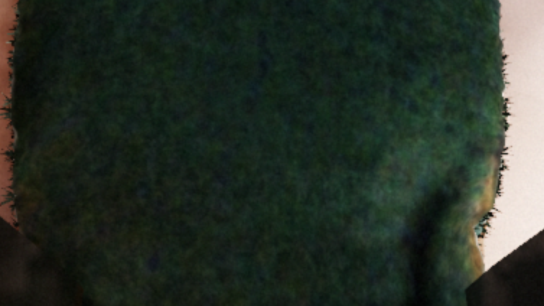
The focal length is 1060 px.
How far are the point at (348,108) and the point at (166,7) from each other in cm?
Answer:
2.2
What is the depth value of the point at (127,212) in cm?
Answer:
10.4
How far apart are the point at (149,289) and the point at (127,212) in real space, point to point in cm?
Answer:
0.9
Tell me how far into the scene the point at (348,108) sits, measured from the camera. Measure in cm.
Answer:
11.2
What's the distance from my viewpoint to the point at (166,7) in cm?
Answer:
11.3
